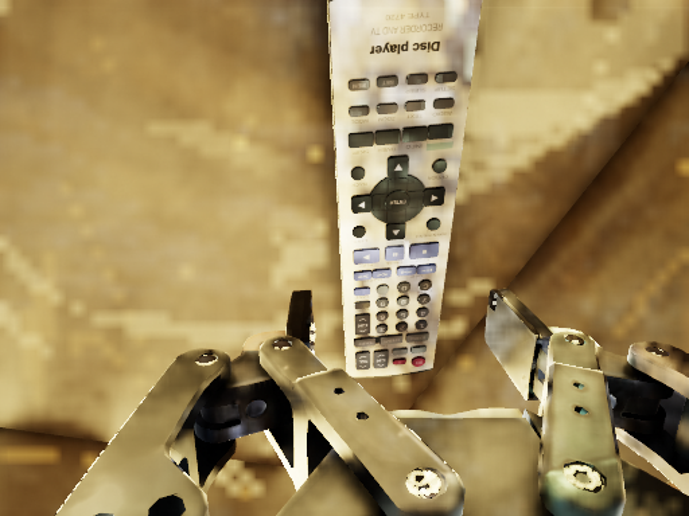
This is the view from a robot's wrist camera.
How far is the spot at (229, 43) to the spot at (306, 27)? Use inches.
1.1 inches
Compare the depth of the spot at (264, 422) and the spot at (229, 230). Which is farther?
The spot at (229, 230)
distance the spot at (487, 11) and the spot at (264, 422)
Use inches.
6.1 inches
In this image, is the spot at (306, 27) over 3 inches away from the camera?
Yes
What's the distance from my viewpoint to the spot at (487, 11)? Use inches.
6.4 inches
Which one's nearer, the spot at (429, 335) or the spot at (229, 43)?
The spot at (229, 43)
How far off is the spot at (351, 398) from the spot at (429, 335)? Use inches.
6.2 inches
